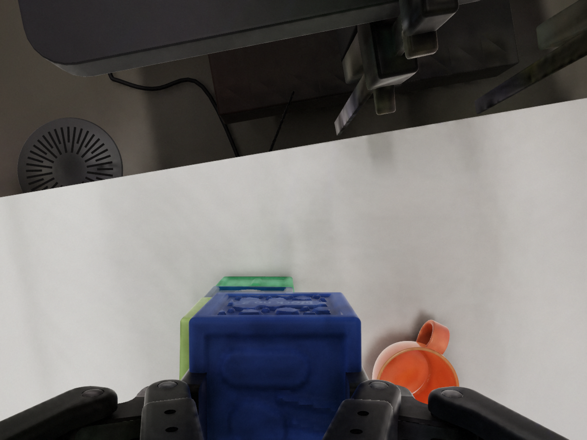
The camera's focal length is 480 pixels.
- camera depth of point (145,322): 37 cm
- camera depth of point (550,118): 37 cm
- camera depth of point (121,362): 37 cm
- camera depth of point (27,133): 102 cm
